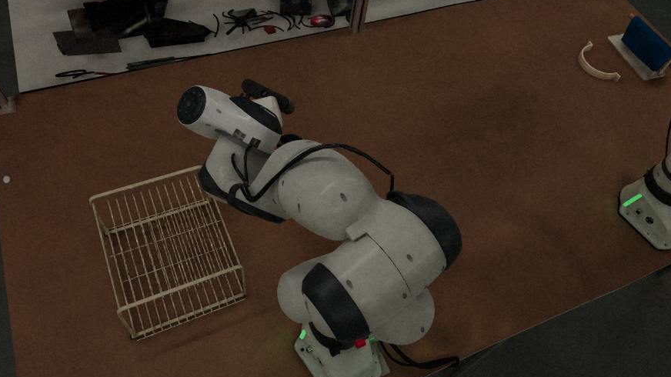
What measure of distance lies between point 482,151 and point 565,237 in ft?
1.167

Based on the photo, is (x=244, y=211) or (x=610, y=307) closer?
(x=244, y=211)

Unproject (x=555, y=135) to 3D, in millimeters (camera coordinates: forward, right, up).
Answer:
(1693, 729, 174)

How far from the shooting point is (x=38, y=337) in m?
1.199

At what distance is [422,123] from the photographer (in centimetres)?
166.0

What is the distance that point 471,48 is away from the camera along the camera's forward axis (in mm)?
1880

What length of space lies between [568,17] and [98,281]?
6.292 feet

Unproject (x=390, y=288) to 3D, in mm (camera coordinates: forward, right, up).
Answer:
(606, 64, -117)

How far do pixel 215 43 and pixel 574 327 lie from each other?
69.91 inches

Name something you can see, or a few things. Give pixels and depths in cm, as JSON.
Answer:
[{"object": "blue towel", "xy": [653, 45], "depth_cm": 182.8}, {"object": "white wire rack", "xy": [128, 187], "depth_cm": 122.6}, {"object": "large white pipe clamp", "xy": [599, 74], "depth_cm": 185.3}]

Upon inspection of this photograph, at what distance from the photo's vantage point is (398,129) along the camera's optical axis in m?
1.636

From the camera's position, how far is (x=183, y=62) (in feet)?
5.550

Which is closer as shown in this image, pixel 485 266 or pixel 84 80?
pixel 485 266

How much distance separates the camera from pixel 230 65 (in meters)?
1.706

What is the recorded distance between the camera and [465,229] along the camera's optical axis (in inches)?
57.64

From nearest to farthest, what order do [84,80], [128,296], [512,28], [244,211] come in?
[244,211] → [128,296] → [84,80] → [512,28]

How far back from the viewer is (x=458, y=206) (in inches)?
59.18

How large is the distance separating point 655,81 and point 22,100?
2.137m
